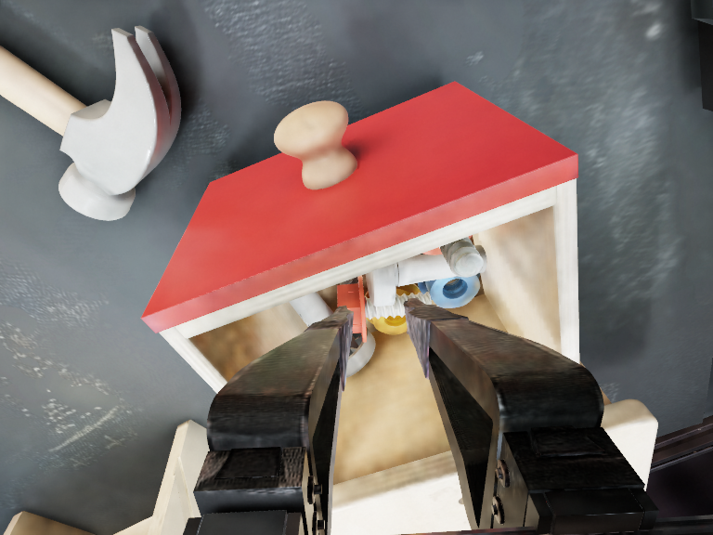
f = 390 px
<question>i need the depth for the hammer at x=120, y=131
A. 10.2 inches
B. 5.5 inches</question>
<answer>B</answer>
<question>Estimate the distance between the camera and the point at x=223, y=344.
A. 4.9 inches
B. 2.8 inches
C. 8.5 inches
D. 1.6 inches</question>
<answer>A</answer>
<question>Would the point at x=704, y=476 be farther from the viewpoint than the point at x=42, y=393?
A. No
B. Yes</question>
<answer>B</answer>
